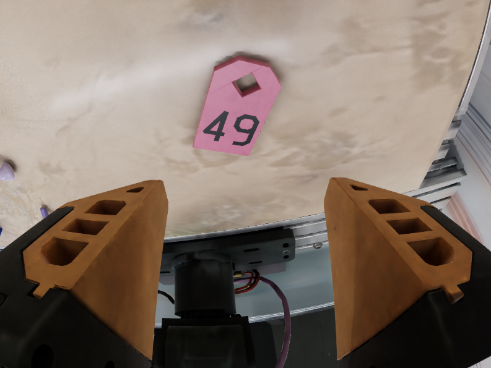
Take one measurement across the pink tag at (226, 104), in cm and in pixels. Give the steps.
Real size ≈ 3.6 cm
Endpoints: (204, 98), (267, 115)
Size in the image = sqrt((267 - 204)^2 + (115 - 98)^2) = 65 px
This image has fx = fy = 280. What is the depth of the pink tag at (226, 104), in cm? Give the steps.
Depth = focal length * real size / size in the image = 280 * 3.6 / 65 = 15.5 cm
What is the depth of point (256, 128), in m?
0.158
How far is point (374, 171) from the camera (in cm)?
21.0
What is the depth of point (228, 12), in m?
0.113
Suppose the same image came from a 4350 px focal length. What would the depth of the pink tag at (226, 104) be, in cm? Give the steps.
Depth = focal length * real size / size in the image = 4350 * 3.6 / 65 = 240.9 cm
